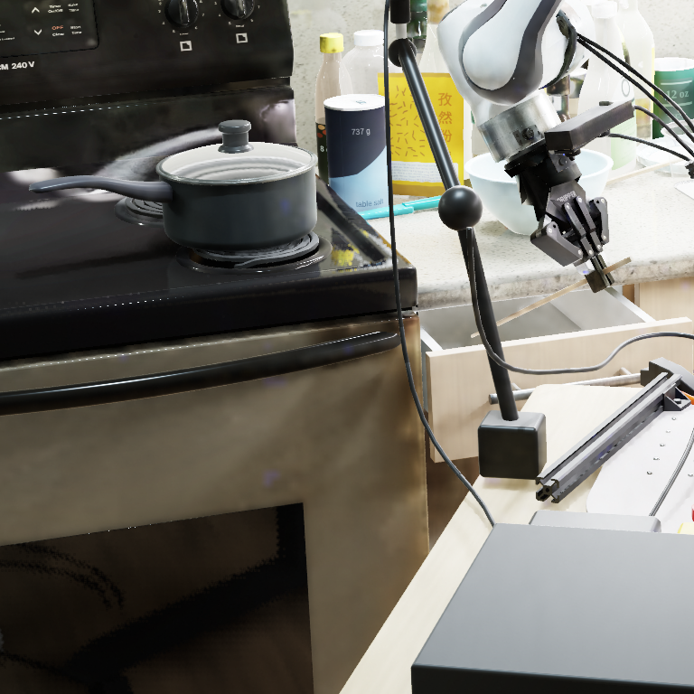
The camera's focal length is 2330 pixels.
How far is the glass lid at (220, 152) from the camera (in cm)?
275.8
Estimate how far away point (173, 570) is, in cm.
262.4
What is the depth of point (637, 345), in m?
2.653
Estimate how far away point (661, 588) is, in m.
1.790
